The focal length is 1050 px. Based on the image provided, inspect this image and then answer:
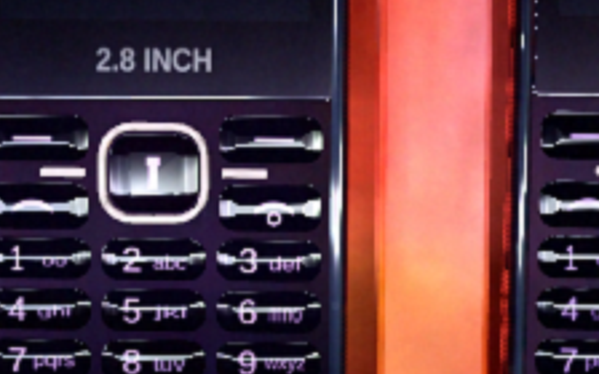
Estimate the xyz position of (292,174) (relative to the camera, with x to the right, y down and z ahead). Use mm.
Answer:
(-1, -2, 147)

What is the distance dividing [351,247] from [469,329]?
2.2cm

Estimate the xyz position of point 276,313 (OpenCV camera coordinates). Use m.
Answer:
(-0.003, 0.018, 0.148)

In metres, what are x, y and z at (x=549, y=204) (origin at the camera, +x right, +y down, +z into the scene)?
(0.035, 0.002, 0.146)

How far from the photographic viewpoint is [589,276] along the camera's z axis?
0.482 ft

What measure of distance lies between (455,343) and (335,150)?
0.105ft

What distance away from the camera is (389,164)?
0.15 meters

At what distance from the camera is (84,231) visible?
14.9 cm

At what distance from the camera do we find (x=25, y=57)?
5.77 inches

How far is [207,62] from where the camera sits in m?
0.15

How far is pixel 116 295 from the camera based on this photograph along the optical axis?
14.9cm

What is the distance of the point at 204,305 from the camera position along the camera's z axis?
149 mm

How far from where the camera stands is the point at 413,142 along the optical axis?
14.6 centimetres

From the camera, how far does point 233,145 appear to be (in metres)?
0.15
